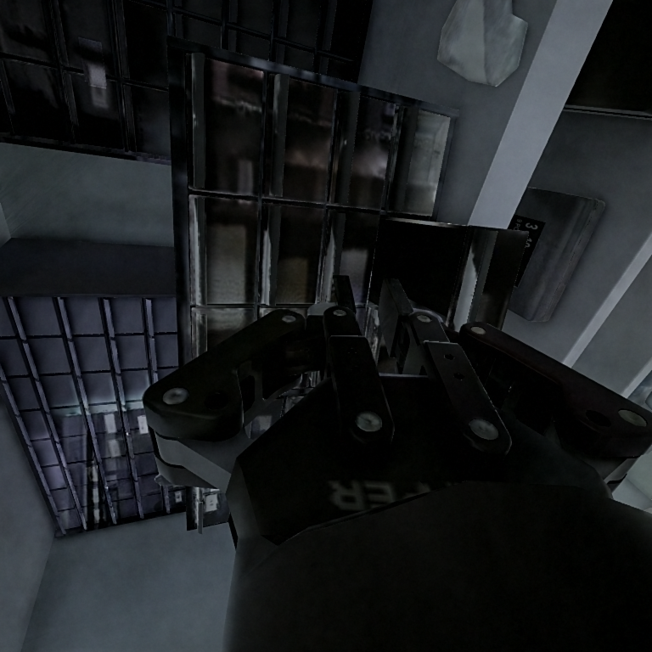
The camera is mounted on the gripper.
Q1. whether the spot at column 219, row 172 is farther from the viewer than the spot at column 387, row 463
A1. yes

Q2. whether the small crumpled bag at pixel column 491, row 45 is farther from the viewer than the spot at column 604, row 407
A2. yes

Q3. whether the spot at column 604, row 388 is farther from the viewer than the spot at column 240, row 221
A3. no

Q4. Can you tell how far the spot at column 59, row 480 is from the camera, in cm? Roughly is fine.
A4. 57 cm

